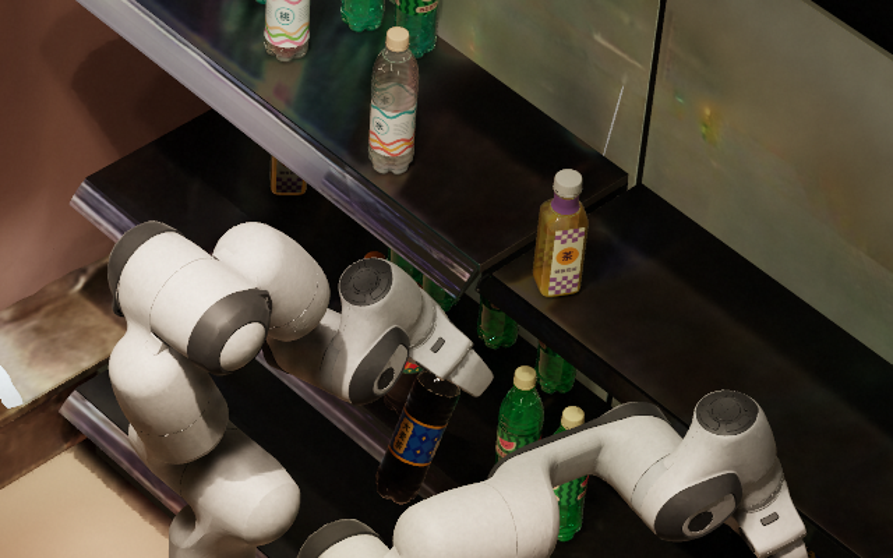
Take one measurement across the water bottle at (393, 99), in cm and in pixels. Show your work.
True span ≈ 6.1 cm
Edge pixels: (371, 99), (416, 101)
Span in the image = √((416 − 371)² + (101 − 99)²) = 45 px
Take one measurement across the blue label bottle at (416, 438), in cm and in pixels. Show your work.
True span ≈ 6.2 cm
Edge pixels: (394, 430), (437, 447)
Span in the image = √((437 − 394)² + (447 − 430)²) = 46 px
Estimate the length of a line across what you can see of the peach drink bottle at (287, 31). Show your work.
True span ≈ 6.3 cm
Edge pixels: (264, 31), (309, 31)
Span in the image = 309 − 264 = 45 px
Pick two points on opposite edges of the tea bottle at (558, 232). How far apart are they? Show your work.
True span ≈ 6.7 cm
Edge pixels: (537, 230), (587, 236)
Span in the image = √((587 − 537)² + (236 − 230)²) = 50 px
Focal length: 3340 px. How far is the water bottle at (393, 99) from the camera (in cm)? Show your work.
Depth = focal length × true span / span in the image = 3340 × 6.1 / 45 = 452.8 cm
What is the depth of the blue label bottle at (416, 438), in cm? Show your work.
Depth = focal length × true span / span in the image = 3340 × 6.2 / 46 = 450.2 cm
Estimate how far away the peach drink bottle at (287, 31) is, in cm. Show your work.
Depth = focal length × true span / span in the image = 3340 × 6.3 / 45 = 467.6 cm
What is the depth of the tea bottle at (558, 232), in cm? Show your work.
Depth = focal length × true span / span in the image = 3340 × 6.7 / 50 = 447.6 cm
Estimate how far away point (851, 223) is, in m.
4.251
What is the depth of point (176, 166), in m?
5.163
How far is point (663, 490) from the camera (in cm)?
372.6
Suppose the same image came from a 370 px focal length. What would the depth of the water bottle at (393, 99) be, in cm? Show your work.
Depth = focal length × true span / span in the image = 370 × 6.1 / 45 = 50.2 cm
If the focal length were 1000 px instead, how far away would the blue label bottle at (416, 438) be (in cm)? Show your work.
Depth = focal length × true span / span in the image = 1000 × 6.2 / 46 = 134.8 cm
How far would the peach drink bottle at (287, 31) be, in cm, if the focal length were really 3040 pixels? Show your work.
Depth = focal length × true span / span in the image = 3040 × 6.3 / 45 = 425.6 cm
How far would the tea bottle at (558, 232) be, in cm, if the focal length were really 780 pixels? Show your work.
Depth = focal length × true span / span in the image = 780 × 6.7 / 50 = 104.5 cm
